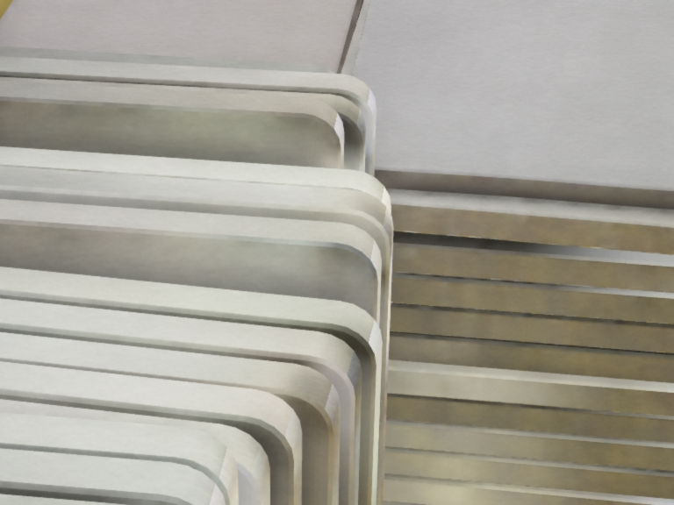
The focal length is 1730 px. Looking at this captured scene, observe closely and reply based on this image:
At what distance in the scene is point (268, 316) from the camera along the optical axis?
22.8cm

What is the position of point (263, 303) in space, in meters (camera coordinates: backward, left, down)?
(-0.231, 0.010, 0.007)

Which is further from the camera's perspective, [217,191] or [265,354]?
[217,191]

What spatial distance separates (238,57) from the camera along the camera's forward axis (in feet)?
1.160

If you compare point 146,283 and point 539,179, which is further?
point 539,179

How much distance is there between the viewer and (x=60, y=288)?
233 mm

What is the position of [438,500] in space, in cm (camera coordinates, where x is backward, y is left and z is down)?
(-34.1, -2.0, 4.9)

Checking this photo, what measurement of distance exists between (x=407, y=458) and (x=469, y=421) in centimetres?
1.5

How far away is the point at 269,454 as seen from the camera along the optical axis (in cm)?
21.1

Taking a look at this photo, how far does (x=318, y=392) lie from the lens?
0.710 feet

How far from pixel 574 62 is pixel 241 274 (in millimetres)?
125

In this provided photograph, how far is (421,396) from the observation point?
1.081ft

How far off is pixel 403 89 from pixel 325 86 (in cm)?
5.2

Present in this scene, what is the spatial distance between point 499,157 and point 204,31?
0.081 meters

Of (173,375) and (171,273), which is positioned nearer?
(173,375)

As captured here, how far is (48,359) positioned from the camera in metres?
0.220

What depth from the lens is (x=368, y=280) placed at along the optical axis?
0.244 metres

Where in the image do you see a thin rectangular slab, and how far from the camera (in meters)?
(614, 309), 0.314 meters
